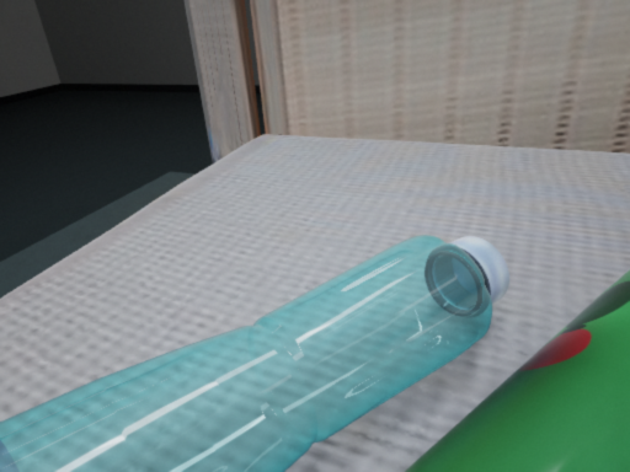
checking depth order, the spot at (324, 444) or the spot at (318, 275) nearer the camera?
Answer:
the spot at (324, 444)
Quick one: depth of the spot at (533, 390)? Round it.
Answer:
about 13cm
Give me the range from the camera to the spot at (607, 210). Round it.
Answer:
about 36cm
Along the viewing direction, how far away is the spot at (183, 184)? Round it.
Answer:
about 47cm
How far is the spot at (183, 184) located from the spot at (81, 307)? Round it.
Answer:
about 21cm
